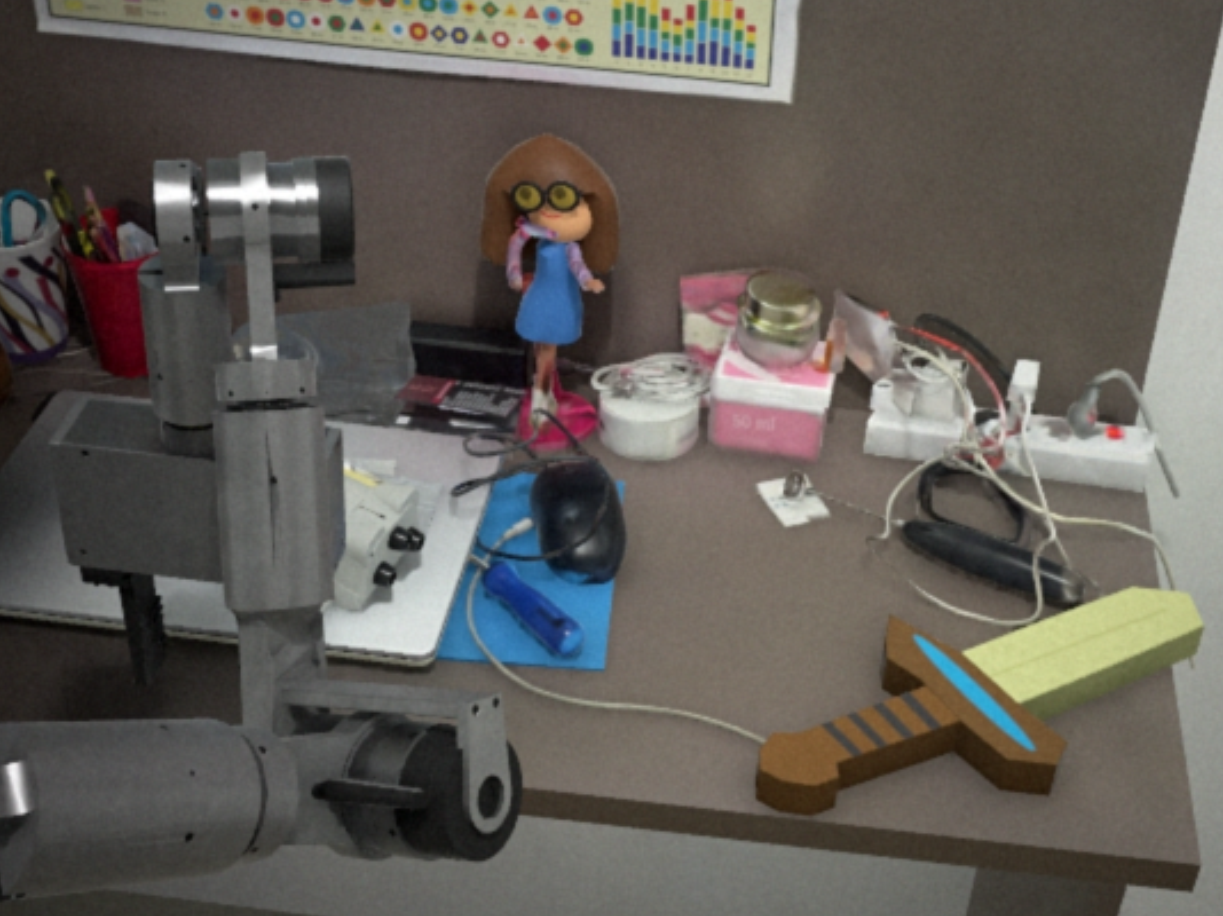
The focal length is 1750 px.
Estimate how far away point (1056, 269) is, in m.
1.401
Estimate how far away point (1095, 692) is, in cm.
123.0
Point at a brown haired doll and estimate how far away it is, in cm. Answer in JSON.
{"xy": [578, 218], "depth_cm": 131.4}
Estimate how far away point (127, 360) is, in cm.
144.8
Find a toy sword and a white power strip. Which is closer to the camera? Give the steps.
Toy sword: at (1082, 658), depth ≈ 122.3 cm
White power strip: at (1100, 452), depth ≈ 141.5 cm
Compare the depths: 122.3 < 141.5
Answer: toy sword
